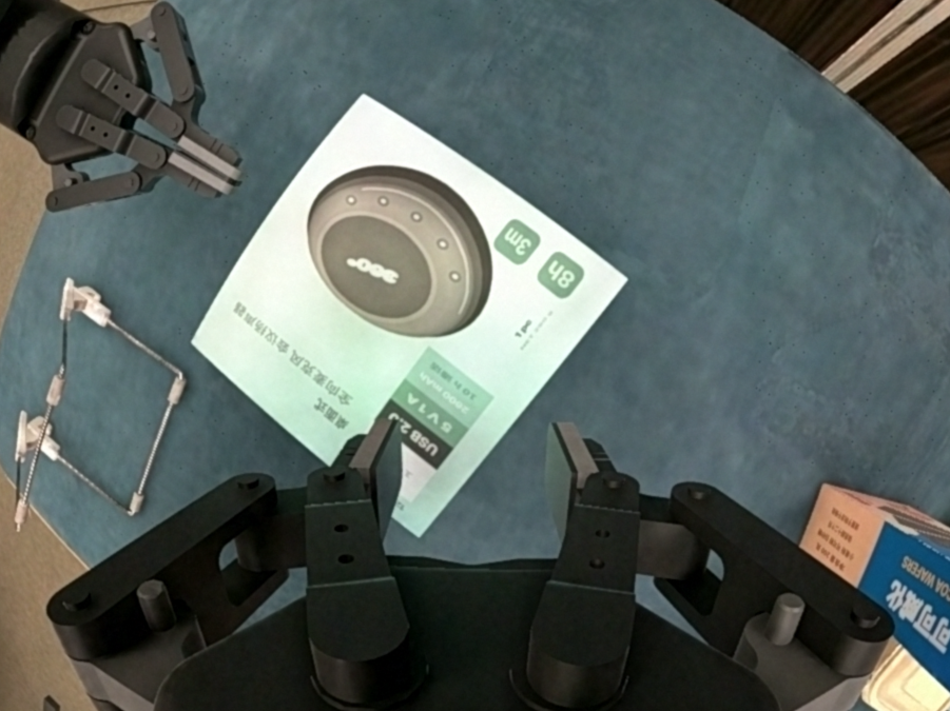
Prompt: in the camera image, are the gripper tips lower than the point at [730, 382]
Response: yes

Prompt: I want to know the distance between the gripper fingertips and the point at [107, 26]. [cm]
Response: 27.8 cm

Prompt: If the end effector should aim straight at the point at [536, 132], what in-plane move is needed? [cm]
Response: right: 3.9 cm, up: 13.3 cm

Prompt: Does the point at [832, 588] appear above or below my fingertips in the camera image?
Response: below

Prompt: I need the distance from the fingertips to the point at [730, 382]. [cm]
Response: 24.0 cm

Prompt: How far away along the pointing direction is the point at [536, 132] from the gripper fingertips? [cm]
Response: 21.5 cm

